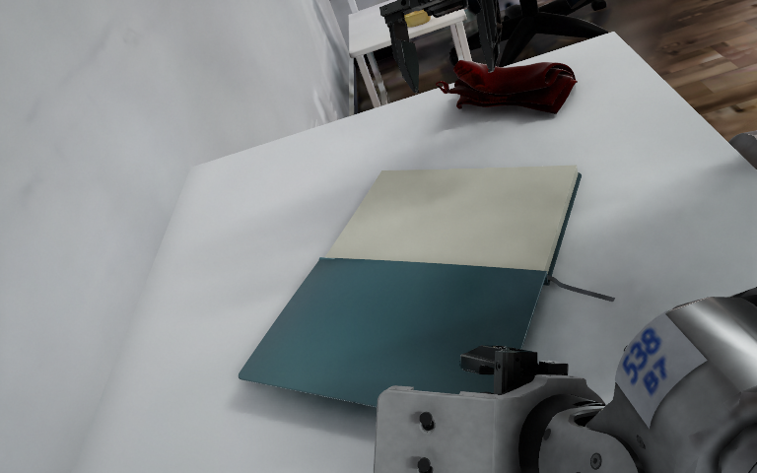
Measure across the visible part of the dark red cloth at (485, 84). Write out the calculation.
True span ≈ 14.8 cm
Opposite edges: (437, 82), (571, 89)
Span in the image = √((571 − 437)² + (89 − 82)²) = 134 px
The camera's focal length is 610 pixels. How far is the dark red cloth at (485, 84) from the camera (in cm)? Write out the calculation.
Depth = focal length × true span / span in the image = 610 × 14.8 / 134 = 67.4 cm
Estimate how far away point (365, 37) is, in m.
2.002
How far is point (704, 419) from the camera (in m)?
0.181
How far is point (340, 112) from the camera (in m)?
2.204
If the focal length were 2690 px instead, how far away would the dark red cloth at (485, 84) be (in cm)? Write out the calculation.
Depth = focal length × true span / span in the image = 2690 × 14.8 / 134 = 297.1 cm
